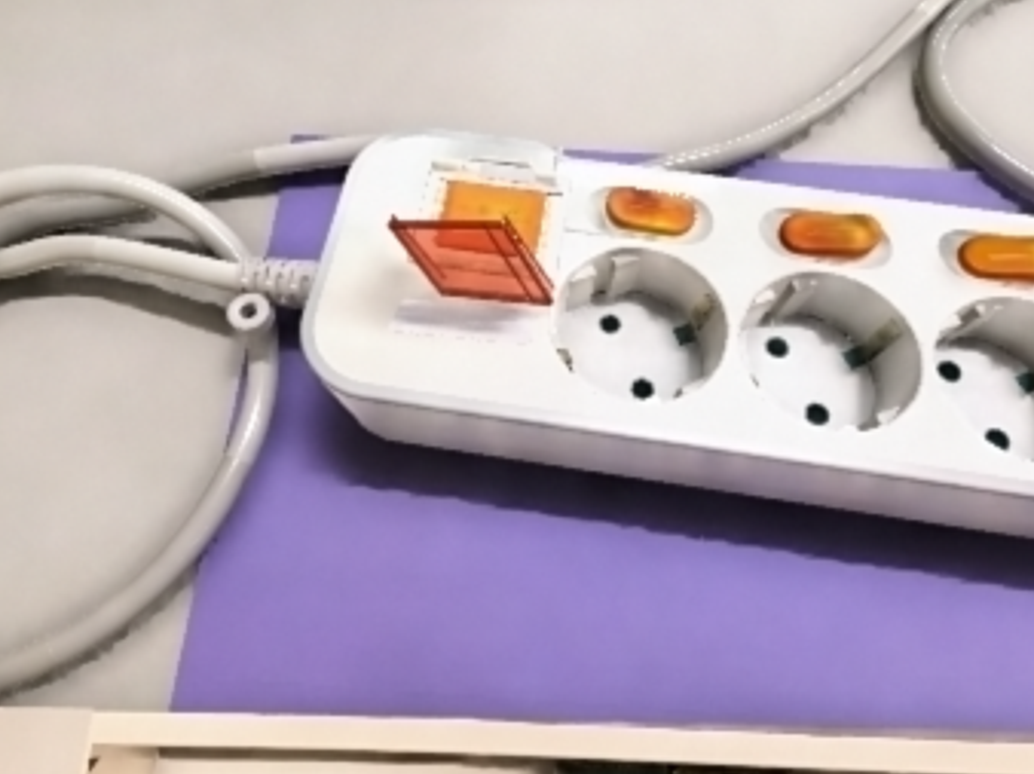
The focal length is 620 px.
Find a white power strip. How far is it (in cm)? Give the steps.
Position in the image: (903, 353)
Edges: (855, 510), (899, 199)
Size in the image = sqrt((899 - 855)^2 + (510 - 199)^2) = 314 px
Actual size ≈ 7.8 cm
Distance = focal length * actual size / size in the image = 620 * 7.8 / 314 = 15.4 cm
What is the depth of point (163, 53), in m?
0.220
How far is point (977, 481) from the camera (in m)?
0.125
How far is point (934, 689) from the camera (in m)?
0.150
